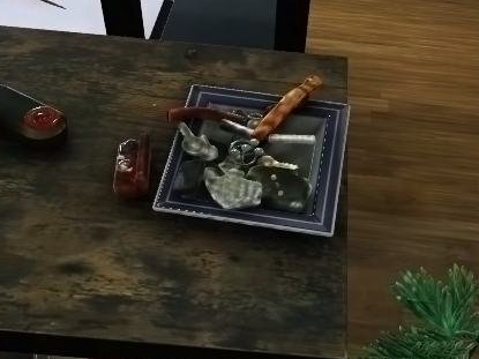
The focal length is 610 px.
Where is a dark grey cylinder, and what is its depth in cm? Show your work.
Pixel: (35, 129)
Opposite edges: (10, 137), (30, 97)
Apparent size = sqrt((30 - 10)^2 + (137 - 97)^2) = 45 px
Physical size: about 3.9 cm
Depth = focal length * physical size / apparent size = 610 * 3.9 / 45 = 52.9 cm
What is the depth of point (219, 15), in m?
1.655
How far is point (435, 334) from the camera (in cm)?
75.4
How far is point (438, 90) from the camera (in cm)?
184.7
